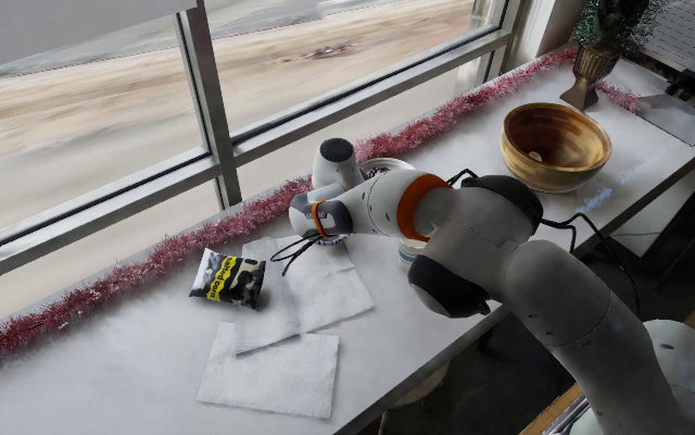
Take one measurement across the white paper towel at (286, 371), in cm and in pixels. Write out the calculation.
Actual span ≈ 27.8 cm
Opposite edges: (207, 361), (334, 377)
Span in the image = √((334 − 207)² + (377 − 361)²) = 128 px
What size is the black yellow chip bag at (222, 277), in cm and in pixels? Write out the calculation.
Actual span ≈ 16.0 cm
Opposite edges: (197, 272), (261, 286)
Span in the image = √((261 − 197)² + (286 − 272)²) = 66 px
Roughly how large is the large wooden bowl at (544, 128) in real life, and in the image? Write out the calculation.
Actual span ≈ 29.4 cm
Opposite edges: (500, 147), (612, 147)
Span in the image = 612 − 500 = 112 px
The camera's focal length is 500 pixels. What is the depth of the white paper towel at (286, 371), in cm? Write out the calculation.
Depth = focal length × actual span / span in the image = 500 × 27.8 / 128 = 108.6 cm
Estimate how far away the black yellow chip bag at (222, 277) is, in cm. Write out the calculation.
Depth = focal length × actual span / span in the image = 500 × 16.0 / 66 = 121.2 cm
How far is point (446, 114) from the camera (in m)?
1.62
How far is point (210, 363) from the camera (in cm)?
108.8
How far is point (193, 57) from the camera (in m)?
1.17
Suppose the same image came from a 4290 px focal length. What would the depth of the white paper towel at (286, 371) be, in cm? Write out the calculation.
Depth = focal length × actual span / span in the image = 4290 × 27.8 / 128 = 931.7 cm
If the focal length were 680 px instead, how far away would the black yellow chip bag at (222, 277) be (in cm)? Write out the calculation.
Depth = focal length × actual span / span in the image = 680 × 16.0 / 66 = 164.8 cm
